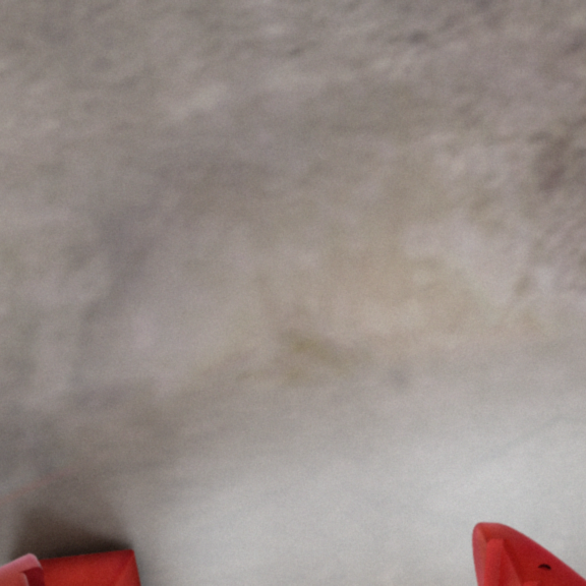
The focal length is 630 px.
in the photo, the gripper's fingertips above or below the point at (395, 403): Below.
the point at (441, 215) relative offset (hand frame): Right: 2 centimetres, up: 4 centimetres, forward: 7 centimetres.
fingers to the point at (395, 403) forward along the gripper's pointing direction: 7 centimetres.
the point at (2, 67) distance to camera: 15 centimetres.
